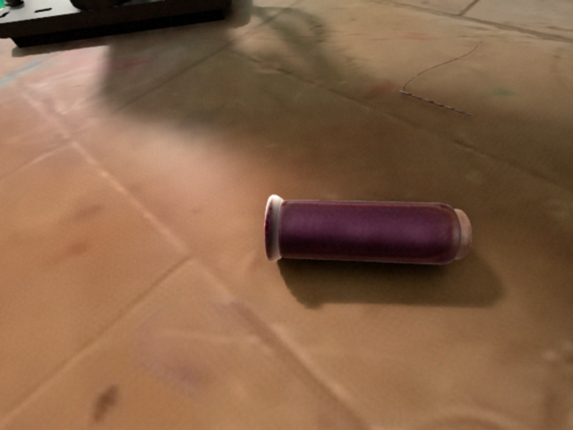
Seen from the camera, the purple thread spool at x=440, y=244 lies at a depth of 3.0 inches.
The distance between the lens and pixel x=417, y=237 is 3.0 inches.
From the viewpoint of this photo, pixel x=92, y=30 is 8.4 inches away.
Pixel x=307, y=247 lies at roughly 3.2 inches from the camera.
